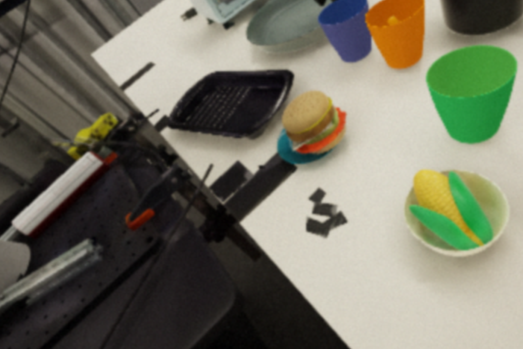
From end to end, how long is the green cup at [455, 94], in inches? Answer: 3.9 inches
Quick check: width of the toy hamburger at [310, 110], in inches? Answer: 3.1 inches
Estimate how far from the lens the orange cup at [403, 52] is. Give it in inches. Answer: 18.2 inches
